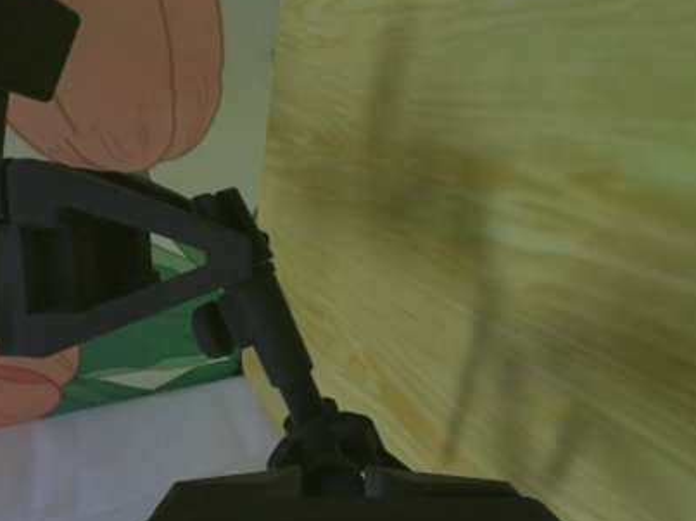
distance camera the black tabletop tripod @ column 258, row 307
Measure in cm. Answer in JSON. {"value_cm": 15.1}
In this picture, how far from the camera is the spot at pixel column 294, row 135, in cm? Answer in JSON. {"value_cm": 46.8}
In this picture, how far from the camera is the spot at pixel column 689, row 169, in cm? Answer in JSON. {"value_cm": 18.2}
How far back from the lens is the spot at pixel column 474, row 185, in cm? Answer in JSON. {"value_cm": 27.1}
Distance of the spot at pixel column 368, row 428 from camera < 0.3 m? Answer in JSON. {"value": true}
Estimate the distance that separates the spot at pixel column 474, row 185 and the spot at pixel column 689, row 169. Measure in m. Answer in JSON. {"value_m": 0.109}
